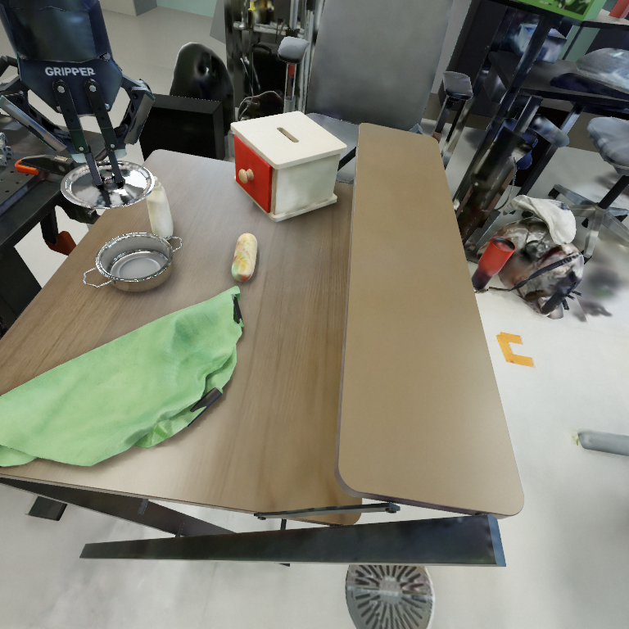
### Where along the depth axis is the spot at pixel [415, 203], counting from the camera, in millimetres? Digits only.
515

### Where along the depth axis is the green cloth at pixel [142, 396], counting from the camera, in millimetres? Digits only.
405

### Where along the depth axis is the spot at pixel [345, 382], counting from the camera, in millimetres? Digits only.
316

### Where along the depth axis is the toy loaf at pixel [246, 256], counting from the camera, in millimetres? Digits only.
547

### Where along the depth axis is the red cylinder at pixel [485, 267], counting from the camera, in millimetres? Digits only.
1565

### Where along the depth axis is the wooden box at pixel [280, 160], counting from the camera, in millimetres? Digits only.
565

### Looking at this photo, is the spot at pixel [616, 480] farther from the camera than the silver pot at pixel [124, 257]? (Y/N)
Y.

